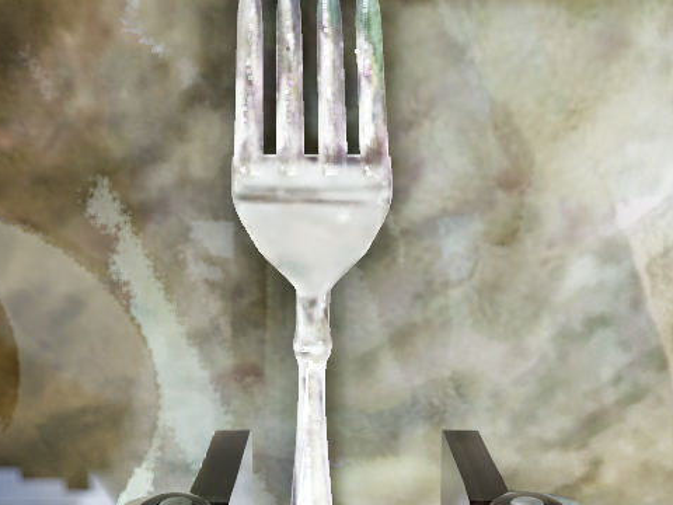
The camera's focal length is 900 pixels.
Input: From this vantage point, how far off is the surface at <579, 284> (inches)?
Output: approx. 7.2 inches
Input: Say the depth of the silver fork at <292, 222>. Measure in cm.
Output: approx. 17.0 centimeters
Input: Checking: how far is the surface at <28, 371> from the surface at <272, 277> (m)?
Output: approx. 0.058 meters
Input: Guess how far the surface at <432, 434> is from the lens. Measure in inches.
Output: approx. 7.9 inches
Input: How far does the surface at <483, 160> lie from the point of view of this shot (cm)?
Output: approx. 17.0 centimeters
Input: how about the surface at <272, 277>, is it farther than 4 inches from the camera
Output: yes
